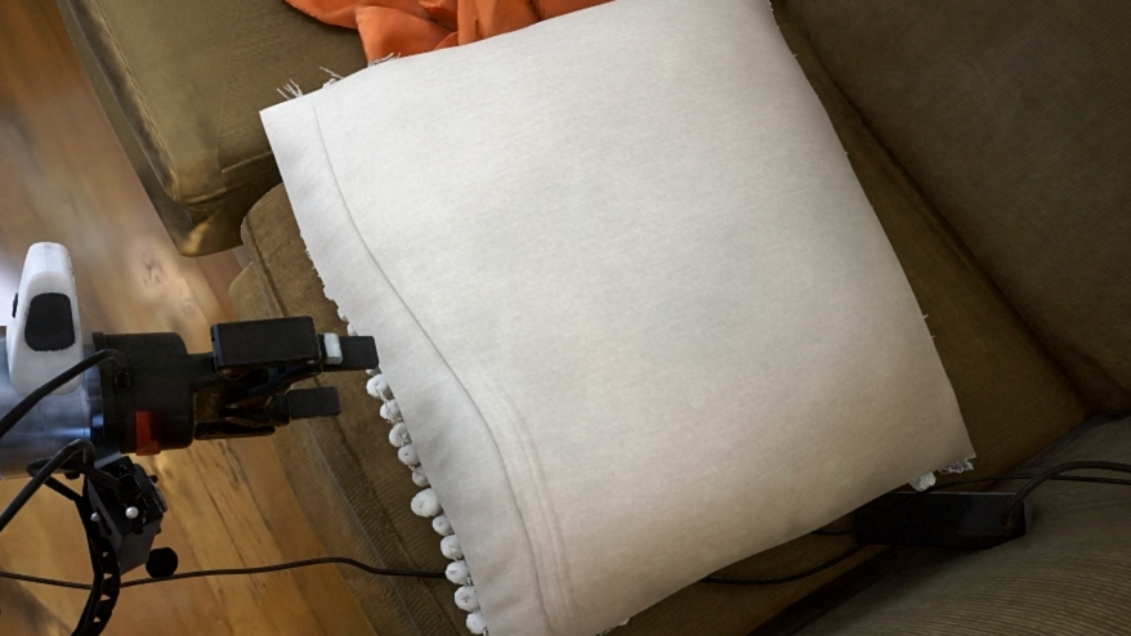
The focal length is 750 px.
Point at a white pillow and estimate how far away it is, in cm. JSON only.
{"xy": [759, 368], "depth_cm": 47.7}
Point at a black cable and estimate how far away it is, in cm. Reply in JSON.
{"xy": [269, 569], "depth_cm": 62.3}
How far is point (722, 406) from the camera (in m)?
0.47
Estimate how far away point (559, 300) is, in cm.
49.2
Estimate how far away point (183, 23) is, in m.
0.67
